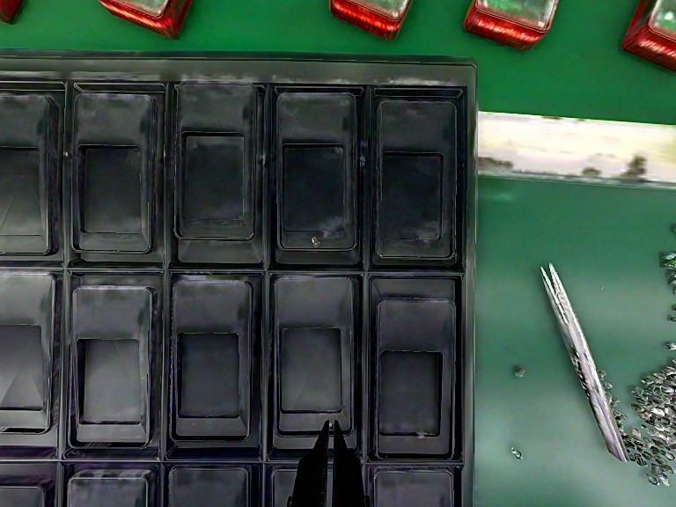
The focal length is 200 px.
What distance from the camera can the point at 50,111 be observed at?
14.0 cm

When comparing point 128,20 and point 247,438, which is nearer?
point 247,438

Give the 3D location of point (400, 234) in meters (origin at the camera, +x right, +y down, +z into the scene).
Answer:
(0.045, -0.014, 0.146)

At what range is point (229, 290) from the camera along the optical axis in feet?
0.464

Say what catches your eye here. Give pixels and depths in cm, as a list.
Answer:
- black tray (214, 261): 14.7 cm
- silver tweezers (577, 356): 14.2 cm

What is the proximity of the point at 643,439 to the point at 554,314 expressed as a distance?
0.362 ft

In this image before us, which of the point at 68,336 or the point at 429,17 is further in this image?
the point at 429,17

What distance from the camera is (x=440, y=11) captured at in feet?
0.558

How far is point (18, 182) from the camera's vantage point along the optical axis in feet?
0.474

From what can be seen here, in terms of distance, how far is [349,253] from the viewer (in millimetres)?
147

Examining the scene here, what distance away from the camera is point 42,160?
14.0 centimetres

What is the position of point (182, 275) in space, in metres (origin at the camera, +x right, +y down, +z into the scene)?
(-0.112, 0.016, 0.146)

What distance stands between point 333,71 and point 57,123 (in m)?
0.200

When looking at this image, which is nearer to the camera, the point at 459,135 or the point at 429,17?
the point at 459,135

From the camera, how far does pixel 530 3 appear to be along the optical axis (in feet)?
0.510

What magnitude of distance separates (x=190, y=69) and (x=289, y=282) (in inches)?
6.50

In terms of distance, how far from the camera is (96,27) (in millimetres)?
168

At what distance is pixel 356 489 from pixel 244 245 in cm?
14.3
